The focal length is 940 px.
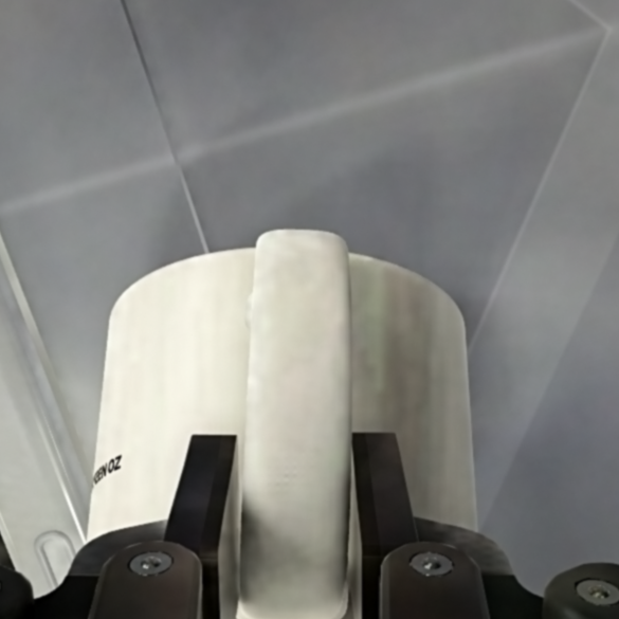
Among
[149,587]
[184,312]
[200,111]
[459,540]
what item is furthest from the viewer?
[200,111]

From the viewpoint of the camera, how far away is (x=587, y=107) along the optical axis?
0.848 feet

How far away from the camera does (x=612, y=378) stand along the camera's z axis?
0.277m

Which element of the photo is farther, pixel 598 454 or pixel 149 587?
pixel 598 454

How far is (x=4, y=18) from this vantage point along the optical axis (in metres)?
0.253

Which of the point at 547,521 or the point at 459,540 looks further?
the point at 547,521

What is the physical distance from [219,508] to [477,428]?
6.43 inches

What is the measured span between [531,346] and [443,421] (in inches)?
3.39

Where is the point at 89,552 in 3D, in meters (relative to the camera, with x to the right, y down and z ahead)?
(-0.029, 0.032, 0.124)

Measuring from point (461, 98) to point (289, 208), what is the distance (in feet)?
0.185

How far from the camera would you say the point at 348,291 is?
0.151 metres

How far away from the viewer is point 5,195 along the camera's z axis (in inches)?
10.35

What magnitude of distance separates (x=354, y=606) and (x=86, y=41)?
179mm

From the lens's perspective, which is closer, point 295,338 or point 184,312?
point 295,338

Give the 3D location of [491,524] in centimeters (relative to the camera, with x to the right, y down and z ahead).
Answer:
(5.6, 6.6, 28.8)

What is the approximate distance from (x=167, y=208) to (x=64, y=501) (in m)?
0.091

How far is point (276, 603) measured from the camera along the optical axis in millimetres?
140

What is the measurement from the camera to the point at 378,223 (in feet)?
0.870

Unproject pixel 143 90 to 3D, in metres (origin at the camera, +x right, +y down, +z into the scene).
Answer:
(-0.046, -0.060, 0.258)

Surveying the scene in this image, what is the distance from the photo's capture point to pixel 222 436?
0.152 m

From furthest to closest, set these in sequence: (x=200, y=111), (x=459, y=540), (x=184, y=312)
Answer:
(x=200, y=111), (x=184, y=312), (x=459, y=540)

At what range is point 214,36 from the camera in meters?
0.255

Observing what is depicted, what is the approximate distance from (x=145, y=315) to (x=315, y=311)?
2.68 inches
